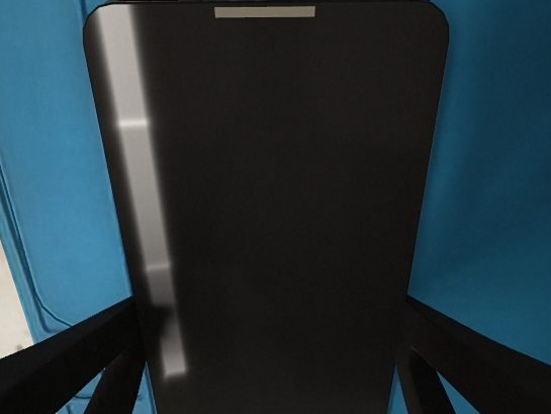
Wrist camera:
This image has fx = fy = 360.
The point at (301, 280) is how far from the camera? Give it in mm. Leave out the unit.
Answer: 88
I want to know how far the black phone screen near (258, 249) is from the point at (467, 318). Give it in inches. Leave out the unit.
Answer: 2.9
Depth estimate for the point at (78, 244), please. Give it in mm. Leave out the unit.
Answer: 103
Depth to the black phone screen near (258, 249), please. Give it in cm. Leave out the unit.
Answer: 8.5
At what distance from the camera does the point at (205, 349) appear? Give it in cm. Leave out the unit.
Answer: 9.7
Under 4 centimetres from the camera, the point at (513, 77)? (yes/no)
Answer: No
